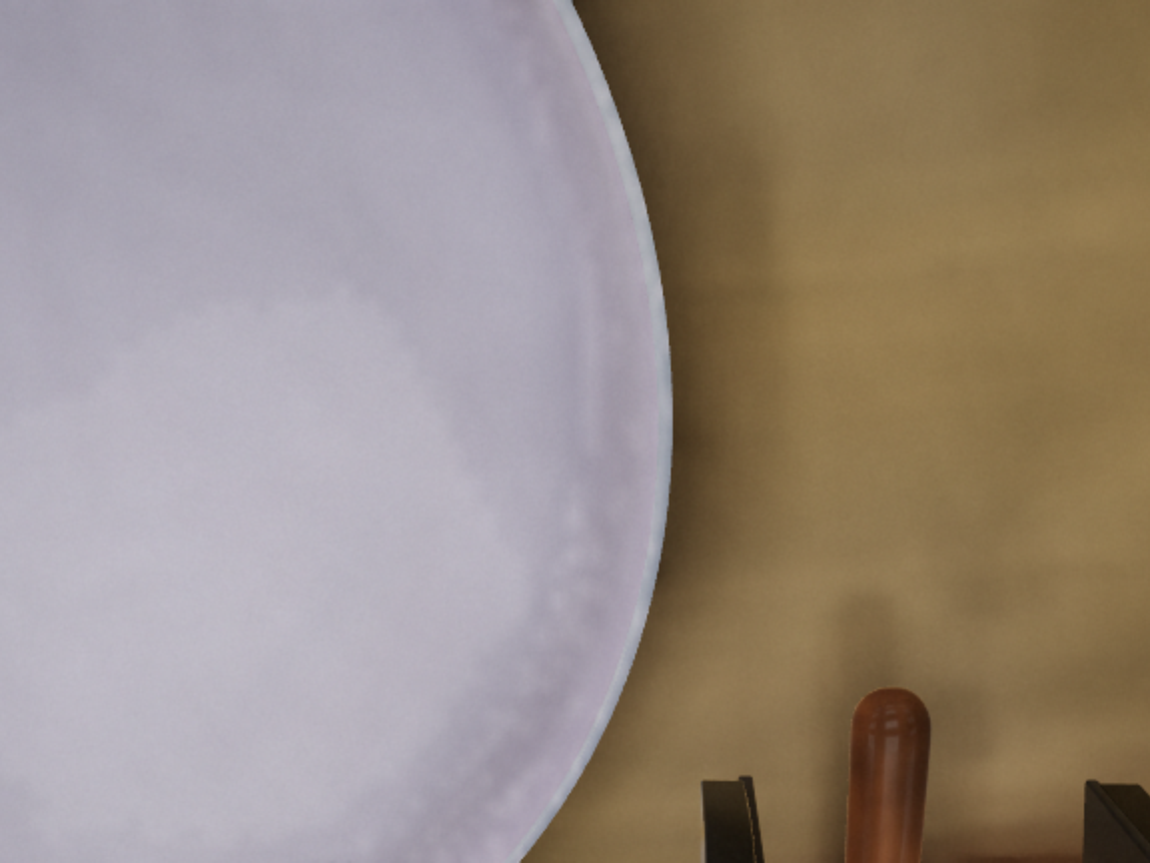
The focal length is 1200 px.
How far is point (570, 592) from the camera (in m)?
0.190
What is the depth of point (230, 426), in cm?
18.2
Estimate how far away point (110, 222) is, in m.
0.172
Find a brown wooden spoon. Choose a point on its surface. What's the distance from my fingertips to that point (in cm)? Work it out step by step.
Where the fingertips would meet: at (911, 842), depth: about 16.3 cm
Brown wooden spoon: at (887, 736), depth: about 18.0 cm
Forward = object depth - fingertip depth = 18.0 - 16.3 = 1.7 cm
Right of the fingertips: about 0.0 cm
Down from the fingertips: about -1.0 cm
Total distance = sqrt(forward^2 + right^2 + down^2) = sqrt(1.7^2 + 0.0^2 + (-1.0)^2) = 2.0 cm
